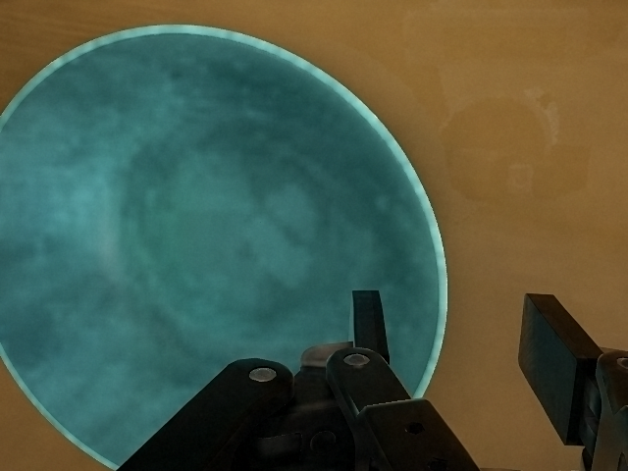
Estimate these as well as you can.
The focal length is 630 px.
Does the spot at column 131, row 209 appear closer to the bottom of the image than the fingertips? no
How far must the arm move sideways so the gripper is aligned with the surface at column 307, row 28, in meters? 0.041m left
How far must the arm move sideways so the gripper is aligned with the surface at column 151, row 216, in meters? 0.111m left
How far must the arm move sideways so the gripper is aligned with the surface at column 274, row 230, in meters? 0.056m left
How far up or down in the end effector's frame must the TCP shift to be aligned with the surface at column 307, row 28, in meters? 0.077m up
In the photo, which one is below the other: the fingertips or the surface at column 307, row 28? the fingertips
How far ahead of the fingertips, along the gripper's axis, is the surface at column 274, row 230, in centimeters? 10.4cm
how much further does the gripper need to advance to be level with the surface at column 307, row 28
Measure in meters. 0.107m
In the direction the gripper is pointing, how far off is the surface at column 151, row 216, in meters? 0.113m
